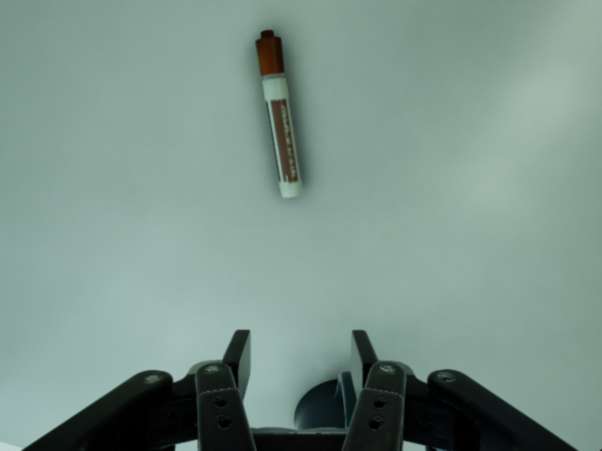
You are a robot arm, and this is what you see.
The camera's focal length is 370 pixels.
How far are the marker seen at 275,92 and the spot at 10,60 from each other, in centimetres? Return JSON. -> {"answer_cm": 20.3}
From the viewpoint of this shot, is the spot at 10,60 under 10cm away? Return JSON. -> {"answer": false}
Which is the more faraway one, the spot at 475,308 or the spot at 582,46? Return JSON. -> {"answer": "spot at 475,308"}
